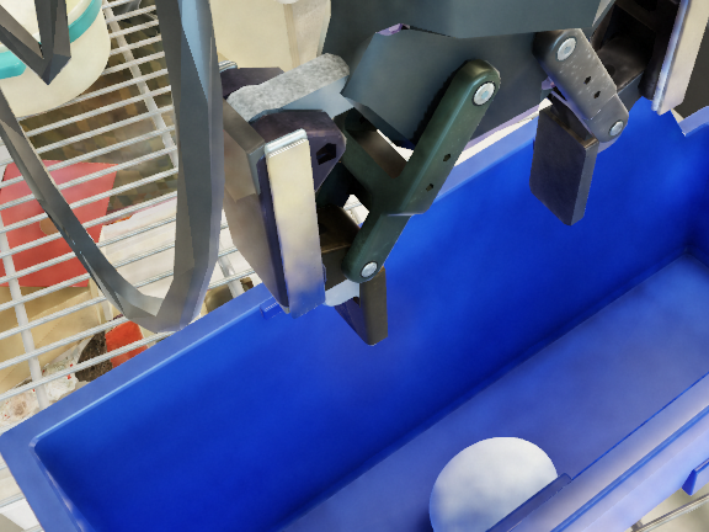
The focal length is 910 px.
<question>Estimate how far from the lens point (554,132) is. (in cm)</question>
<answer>roughly 28.2 centimetres</answer>
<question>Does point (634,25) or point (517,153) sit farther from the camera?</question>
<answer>point (517,153)</answer>
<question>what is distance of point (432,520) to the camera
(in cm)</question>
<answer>roughly 36.9 centimetres</answer>
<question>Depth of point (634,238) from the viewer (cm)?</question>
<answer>roughly 45.1 centimetres</answer>
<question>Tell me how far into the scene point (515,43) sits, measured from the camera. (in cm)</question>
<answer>roughly 21.5 centimetres</answer>
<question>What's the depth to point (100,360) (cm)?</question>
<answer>roughly 47.3 centimetres</answer>
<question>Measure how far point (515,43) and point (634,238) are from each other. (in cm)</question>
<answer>roughly 26.0 centimetres</answer>
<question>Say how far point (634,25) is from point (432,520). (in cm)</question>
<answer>roughly 20.8 centimetres</answer>
